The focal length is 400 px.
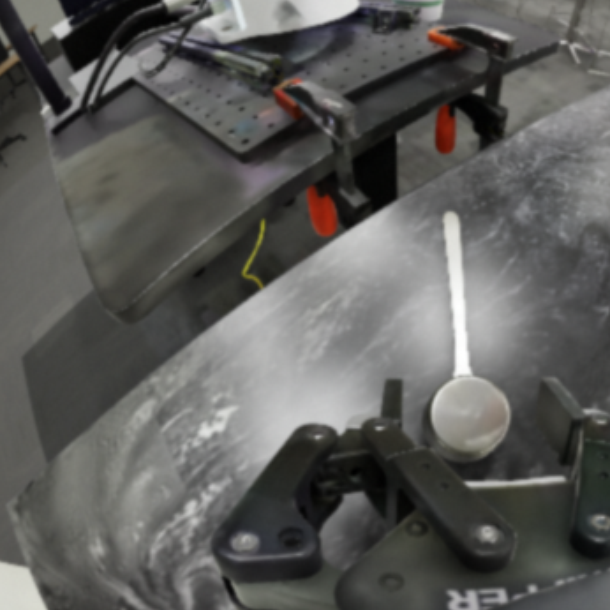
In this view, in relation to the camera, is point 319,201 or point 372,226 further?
point 319,201

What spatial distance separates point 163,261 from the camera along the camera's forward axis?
274 mm

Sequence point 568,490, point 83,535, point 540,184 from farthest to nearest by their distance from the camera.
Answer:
point 540,184 > point 83,535 > point 568,490

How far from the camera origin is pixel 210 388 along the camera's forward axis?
226 mm

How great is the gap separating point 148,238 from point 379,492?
0.828 ft

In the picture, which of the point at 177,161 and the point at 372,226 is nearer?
the point at 372,226

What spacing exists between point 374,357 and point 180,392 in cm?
11.8

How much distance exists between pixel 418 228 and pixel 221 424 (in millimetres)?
174

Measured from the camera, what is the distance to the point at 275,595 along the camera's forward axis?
6.8 centimetres

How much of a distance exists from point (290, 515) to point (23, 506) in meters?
0.266

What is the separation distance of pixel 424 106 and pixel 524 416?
28.0 centimetres

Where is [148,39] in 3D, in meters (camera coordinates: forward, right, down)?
(0.607, -0.328, -0.492)

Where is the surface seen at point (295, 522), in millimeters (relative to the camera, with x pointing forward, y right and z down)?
(78, -4, 47)

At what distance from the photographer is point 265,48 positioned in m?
0.405

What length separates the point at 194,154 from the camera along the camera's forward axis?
335mm

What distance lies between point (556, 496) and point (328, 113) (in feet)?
0.836

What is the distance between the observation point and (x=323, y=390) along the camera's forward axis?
0.210 meters

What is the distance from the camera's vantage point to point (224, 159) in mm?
319

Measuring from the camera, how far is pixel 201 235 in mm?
277

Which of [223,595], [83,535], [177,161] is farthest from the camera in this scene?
[177,161]

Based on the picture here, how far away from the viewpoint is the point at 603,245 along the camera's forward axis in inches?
8.39

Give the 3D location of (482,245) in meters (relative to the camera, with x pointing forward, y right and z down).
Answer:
(0.233, 0.112, -0.039)
